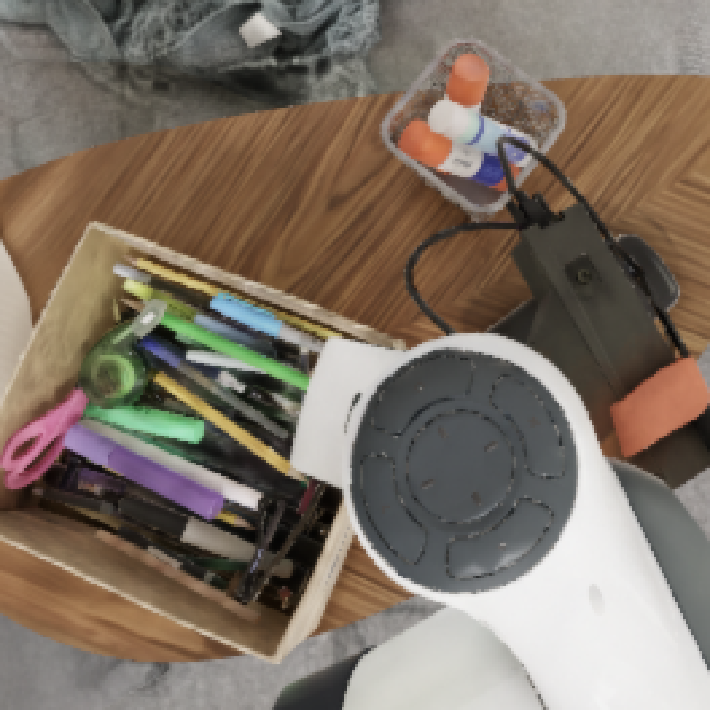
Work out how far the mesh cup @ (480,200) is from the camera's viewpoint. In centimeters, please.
70.4 cm.

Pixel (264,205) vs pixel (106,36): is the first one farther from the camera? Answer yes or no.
No.

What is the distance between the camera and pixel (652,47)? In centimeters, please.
113.4 cm.

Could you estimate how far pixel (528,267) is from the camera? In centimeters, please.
46.7 cm.

